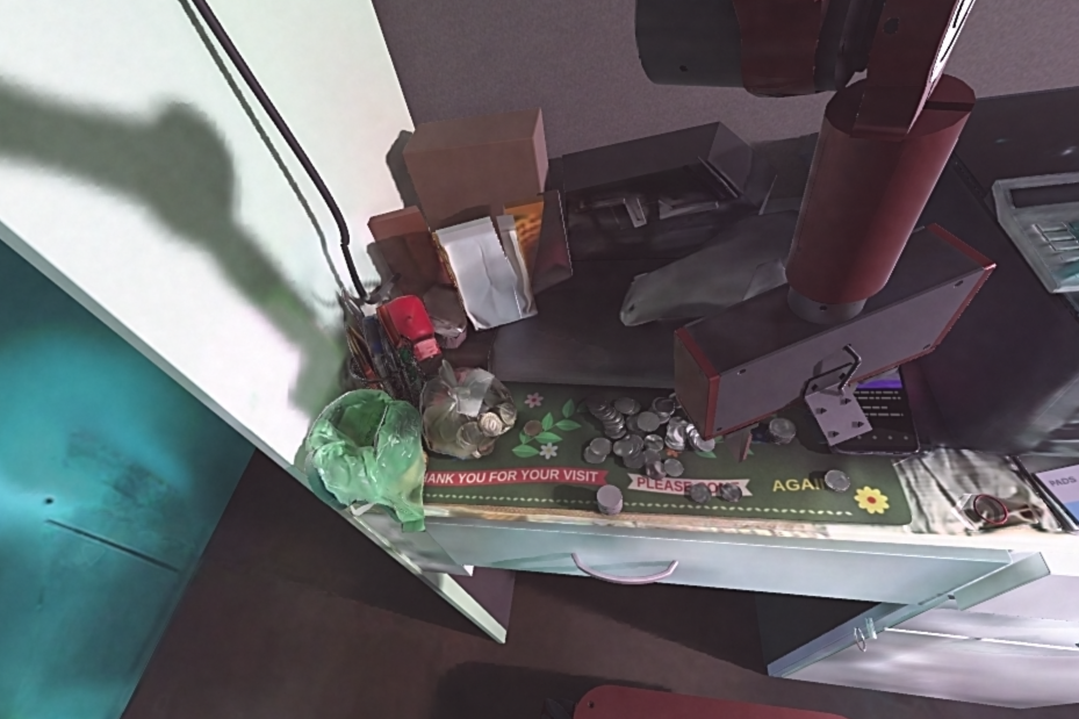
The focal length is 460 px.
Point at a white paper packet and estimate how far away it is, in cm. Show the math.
Location: (489, 296)
Opposite edges: (455, 287), (526, 269)
Size in the image = sqrt((526 - 455)^2 + (287 - 269)^2) = 73 px
Real size: about 9.1 cm
Distance from the camera = focal length * real size / size in the image = 460 * 9.1 / 73 = 57.3 cm
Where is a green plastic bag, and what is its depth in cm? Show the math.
Location: (387, 459)
Opposite edges: (362, 389), (364, 510)
Size in the image = sqrt((364 - 362)^2 + (510 - 389)^2) = 121 px
Real size: about 13.1 cm
Distance from the camera = focal length * real size / size in the image = 460 * 13.1 / 121 = 49.8 cm
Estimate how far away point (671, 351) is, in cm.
55.5
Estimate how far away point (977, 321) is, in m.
0.43
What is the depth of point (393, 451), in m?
0.46
